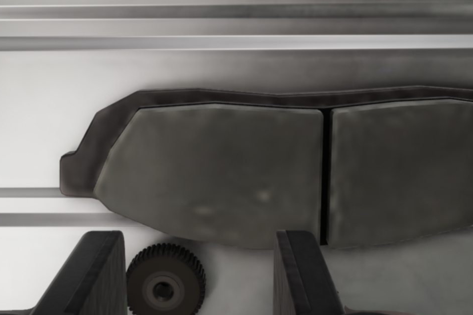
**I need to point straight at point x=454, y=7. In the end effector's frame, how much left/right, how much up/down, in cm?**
Shift 5.8 cm to the right and 5.1 cm up.

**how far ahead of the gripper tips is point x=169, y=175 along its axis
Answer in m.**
Roughly 0.030 m.

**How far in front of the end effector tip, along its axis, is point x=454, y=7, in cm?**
Around 4.1 cm forward.

